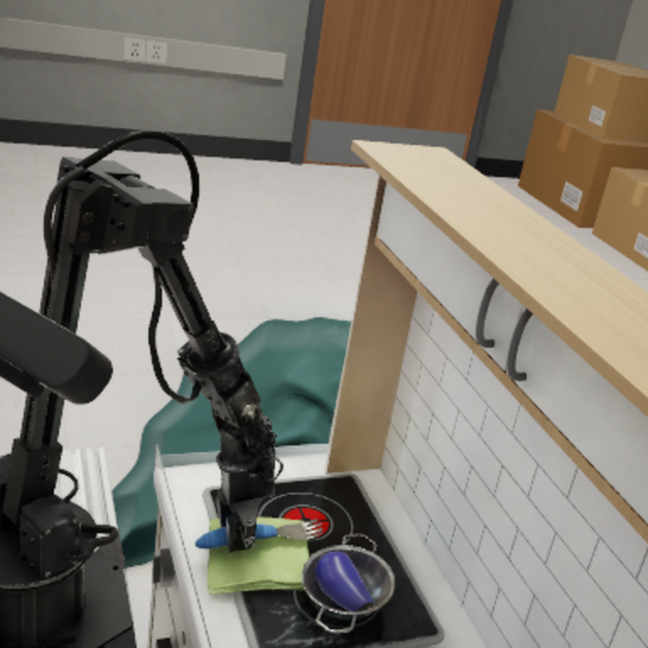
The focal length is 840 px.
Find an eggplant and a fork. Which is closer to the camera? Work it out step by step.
Eggplant: pixel (341, 589), depth ≈ 82.9 cm
Fork: pixel (297, 529), depth ≈ 91.2 cm
Compare the depths: 82.9 < 91.2
Closer to the camera: eggplant
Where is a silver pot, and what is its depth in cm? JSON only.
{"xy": [367, 567], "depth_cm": 88.3}
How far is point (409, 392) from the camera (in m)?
0.998
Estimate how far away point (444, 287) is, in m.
0.772
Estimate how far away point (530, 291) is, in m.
0.585
